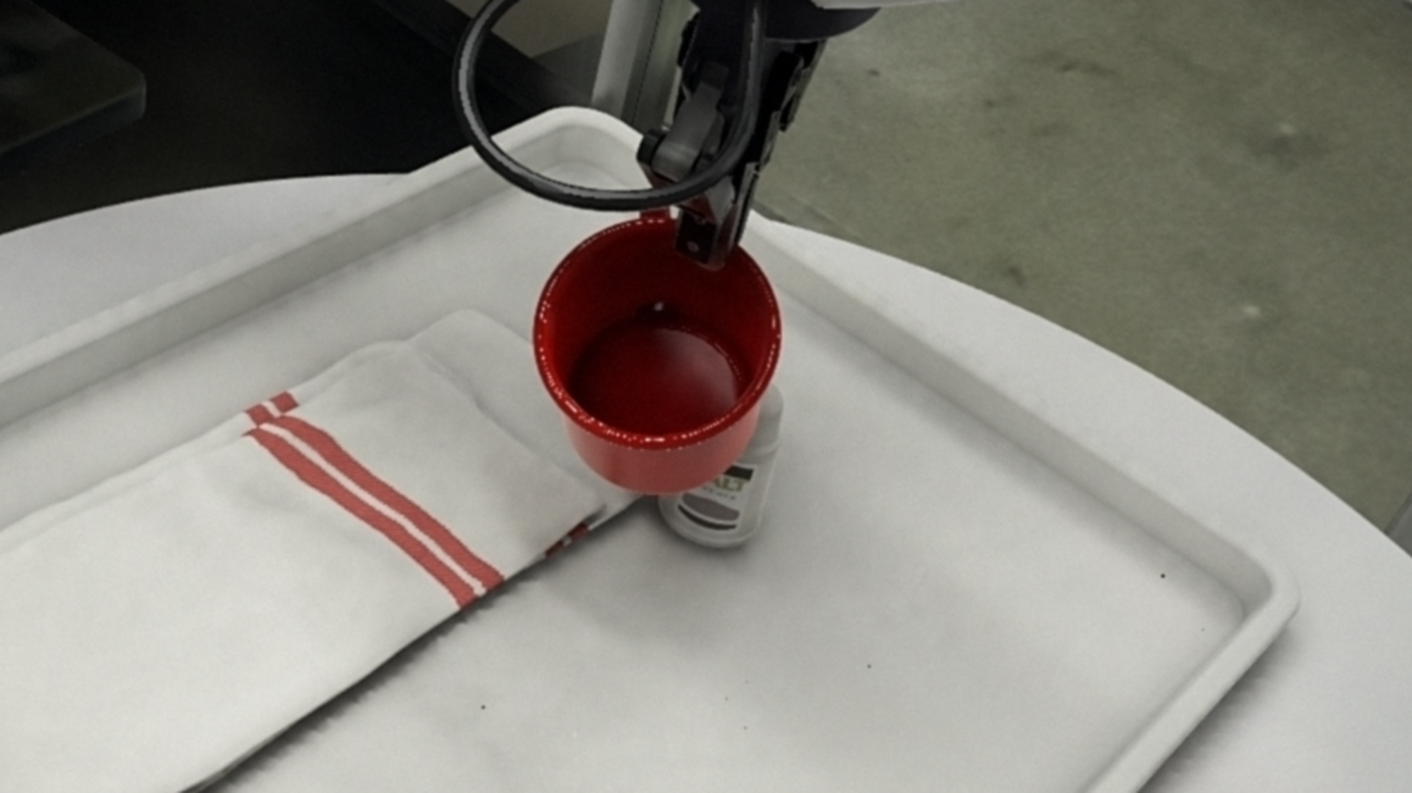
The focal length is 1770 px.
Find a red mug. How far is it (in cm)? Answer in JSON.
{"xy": [702, 343], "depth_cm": 73.0}
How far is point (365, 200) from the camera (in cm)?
84.5
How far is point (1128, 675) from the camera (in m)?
0.76
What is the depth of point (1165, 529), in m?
0.81
